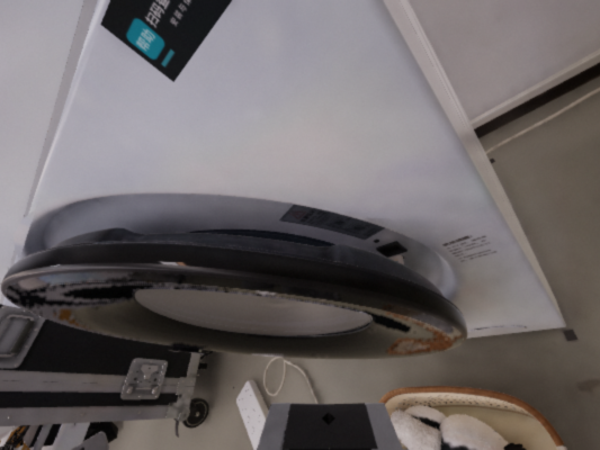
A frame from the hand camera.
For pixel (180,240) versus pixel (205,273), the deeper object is pixel (180,240).
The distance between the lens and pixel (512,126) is 677 mm.
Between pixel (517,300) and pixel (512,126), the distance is 605 mm.
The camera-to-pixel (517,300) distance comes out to 308 mm.
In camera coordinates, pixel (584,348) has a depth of 425 mm.
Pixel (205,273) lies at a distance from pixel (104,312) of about 251 mm.
